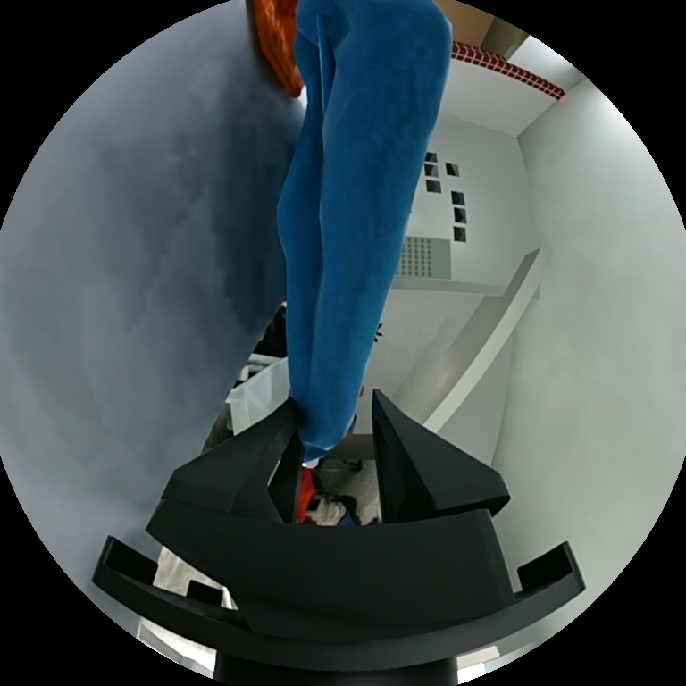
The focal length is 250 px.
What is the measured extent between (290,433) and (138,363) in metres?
0.062

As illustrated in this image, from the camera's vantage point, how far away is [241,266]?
0.155 metres

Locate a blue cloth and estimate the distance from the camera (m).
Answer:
(318,206), 0.093 m

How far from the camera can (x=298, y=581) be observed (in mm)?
28

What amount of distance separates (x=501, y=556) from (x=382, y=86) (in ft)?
0.301

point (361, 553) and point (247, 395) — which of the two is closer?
point (361, 553)

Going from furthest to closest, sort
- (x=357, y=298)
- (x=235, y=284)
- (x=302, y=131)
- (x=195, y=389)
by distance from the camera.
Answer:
1. (x=235, y=284)
2. (x=195, y=389)
3. (x=302, y=131)
4. (x=357, y=298)

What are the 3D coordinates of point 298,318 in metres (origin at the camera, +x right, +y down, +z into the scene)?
(-0.017, -0.010, 0.095)

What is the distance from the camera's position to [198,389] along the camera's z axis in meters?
0.109

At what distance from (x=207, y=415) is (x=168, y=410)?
0.033m

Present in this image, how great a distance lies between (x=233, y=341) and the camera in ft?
0.489

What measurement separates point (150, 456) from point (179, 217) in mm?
101

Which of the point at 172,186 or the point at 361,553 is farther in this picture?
the point at 172,186

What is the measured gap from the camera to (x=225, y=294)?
0.136m

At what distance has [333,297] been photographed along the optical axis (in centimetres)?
6.4

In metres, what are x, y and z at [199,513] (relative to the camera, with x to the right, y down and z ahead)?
(-0.028, 0.033, 0.035)

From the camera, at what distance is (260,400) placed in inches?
33.31

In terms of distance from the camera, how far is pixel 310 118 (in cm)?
8.1
